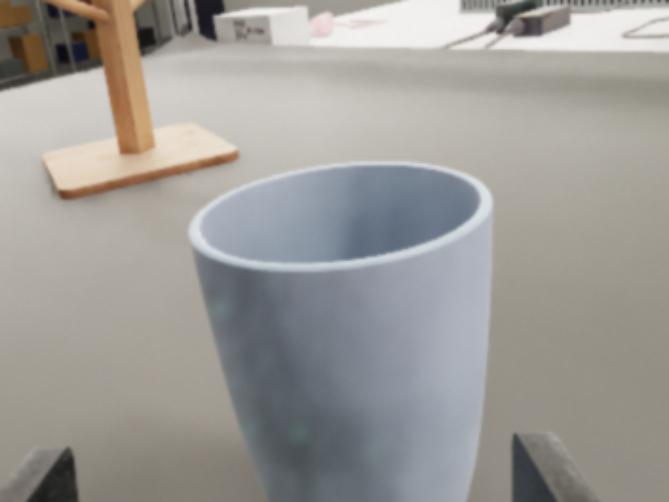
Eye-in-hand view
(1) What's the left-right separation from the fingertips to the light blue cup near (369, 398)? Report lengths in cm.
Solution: 1.6 to the right
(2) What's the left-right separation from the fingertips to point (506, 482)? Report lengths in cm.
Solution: 6.6 to the right
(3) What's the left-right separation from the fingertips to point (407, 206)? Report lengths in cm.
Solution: 3.0 to the right
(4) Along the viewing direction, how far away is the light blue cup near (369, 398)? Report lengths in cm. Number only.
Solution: 17.3
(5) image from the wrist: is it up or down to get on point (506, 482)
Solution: down
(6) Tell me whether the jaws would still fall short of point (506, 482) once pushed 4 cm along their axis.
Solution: yes
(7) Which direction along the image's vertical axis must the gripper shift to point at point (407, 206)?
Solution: up
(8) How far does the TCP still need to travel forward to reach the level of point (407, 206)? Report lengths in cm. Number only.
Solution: 7.7
